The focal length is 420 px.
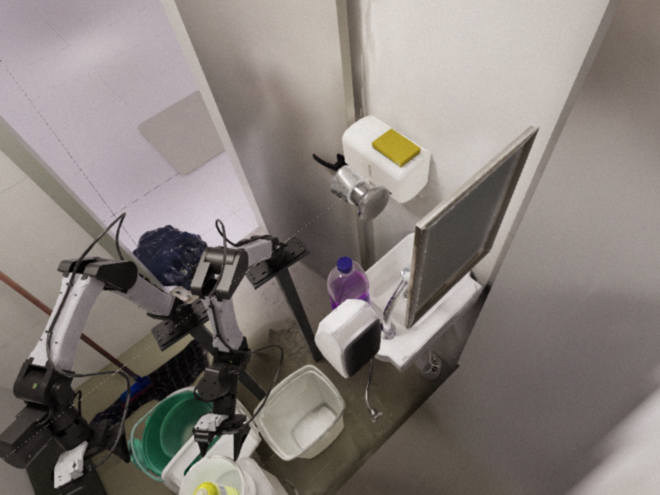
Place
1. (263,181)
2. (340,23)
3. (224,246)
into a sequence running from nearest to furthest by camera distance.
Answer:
(224,246), (340,23), (263,181)

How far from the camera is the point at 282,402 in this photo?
172.6cm

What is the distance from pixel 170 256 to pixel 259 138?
1012mm

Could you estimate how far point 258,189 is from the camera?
209.6cm

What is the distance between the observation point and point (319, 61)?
1124 millimetres

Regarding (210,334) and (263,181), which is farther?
(263,181)

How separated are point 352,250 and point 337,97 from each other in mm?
811

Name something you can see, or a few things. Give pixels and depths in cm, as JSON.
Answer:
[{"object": "framed mirror", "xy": [483, 211], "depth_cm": 82.6}, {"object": "white waste bin", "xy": [309, 387], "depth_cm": 180.0}]

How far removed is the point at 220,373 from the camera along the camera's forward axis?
3.196 ft

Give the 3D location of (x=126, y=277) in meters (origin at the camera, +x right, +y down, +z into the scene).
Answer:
(-0.440, 0.064, 0.906)

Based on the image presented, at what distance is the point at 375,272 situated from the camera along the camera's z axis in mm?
1396

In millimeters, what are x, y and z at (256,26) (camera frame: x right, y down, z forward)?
(-210, -632, 1194)

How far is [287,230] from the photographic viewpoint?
2.242 meters

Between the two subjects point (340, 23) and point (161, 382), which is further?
point (161, 382)

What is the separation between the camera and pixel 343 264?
1.046m

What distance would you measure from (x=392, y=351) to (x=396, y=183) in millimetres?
481

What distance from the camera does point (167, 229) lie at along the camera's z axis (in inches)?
96.44

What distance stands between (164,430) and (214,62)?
1.286m
